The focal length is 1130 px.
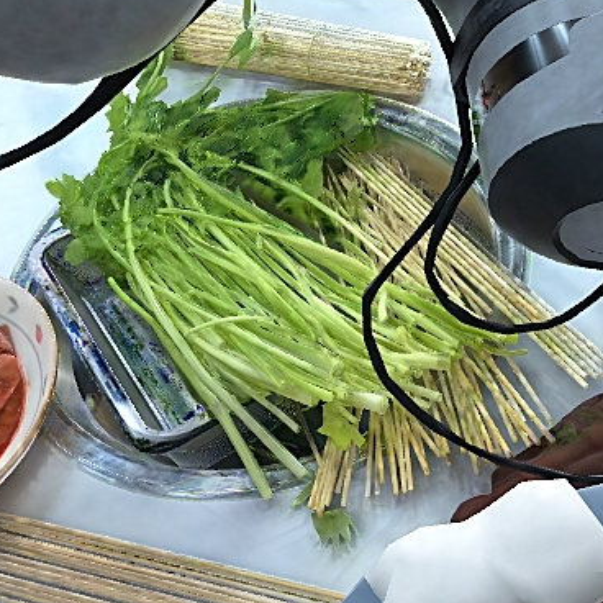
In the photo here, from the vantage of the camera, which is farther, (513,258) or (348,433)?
(513,258)

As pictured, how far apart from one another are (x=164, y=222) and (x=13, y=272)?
15.1 centimetres

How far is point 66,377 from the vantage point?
2.869 ft

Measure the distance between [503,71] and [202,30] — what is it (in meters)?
0.617

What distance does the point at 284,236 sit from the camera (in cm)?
80.6

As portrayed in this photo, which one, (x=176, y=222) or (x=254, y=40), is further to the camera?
(x=254, y=40)

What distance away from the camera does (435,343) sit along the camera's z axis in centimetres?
72.7

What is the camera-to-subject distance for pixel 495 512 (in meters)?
0.120

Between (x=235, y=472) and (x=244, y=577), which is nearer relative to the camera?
(x=244, y=577)

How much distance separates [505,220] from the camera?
0.447 meters

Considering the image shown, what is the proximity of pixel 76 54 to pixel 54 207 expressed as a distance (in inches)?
24.52

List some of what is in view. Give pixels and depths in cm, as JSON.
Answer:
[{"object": "skewers", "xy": [471, 430], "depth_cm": 70.7}]

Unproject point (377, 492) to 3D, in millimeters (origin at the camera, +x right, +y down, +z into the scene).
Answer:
(47, 118, 696)

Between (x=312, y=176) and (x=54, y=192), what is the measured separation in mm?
201

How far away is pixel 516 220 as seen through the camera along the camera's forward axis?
1.444ft

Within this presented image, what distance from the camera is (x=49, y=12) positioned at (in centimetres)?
32.6

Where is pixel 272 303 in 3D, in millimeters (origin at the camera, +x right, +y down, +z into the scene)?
(-19, 2, 762)

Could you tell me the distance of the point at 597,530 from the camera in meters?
0.115
